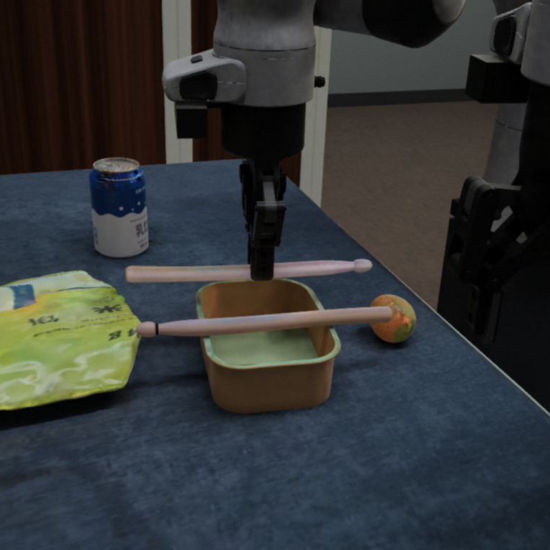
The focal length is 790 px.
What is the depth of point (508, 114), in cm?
103.2
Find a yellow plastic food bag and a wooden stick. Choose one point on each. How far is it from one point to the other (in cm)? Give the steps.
Yellow plastic food bag: pixel (31, 362), depth ≈ 68.4 cm
Wooden stick: pixel (134, 274), depth ≈ 74.6 cm
Offset across the image ≈ 10.8 cm
Depth offset = 74.6 − 68.4 = 6.2 cm
Distance = √(offset across the image² + depth offset²) = √(10.8² + 6.2²) = 12.5 cm
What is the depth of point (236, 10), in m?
0.636
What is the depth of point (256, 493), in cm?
61.2
